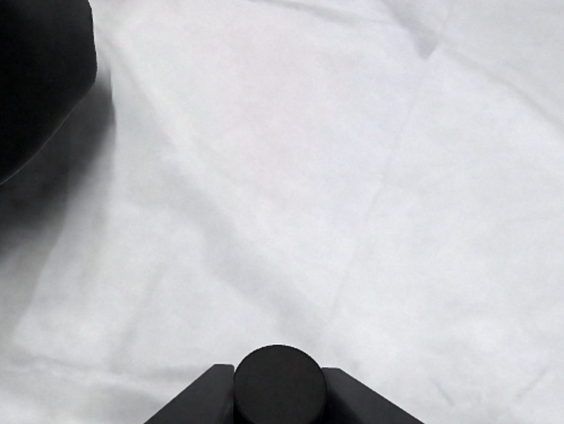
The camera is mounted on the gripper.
- Does the camera see the spot at (489, 197) from a shorter distance than the spot at (299, 53)? Write 1 for yes and 0 for no.
- 1
- From the camera, how far is the spot at (393, 232)? Tell me briefly.
- 257 mm or so.
- Tell me the distance between the camera and the spot at (418, 152). Tell me briefly.
- The camera is 296 mm from the spot at (418, 152).
- The spot at (379, 261) from the spot at (299, 53), distance? Tell me briefly.
- 170 mm
- Please tell me the depth of the spot at (387, 229) as seen from the camera. Tell me briefly.
- That's 257 mm.
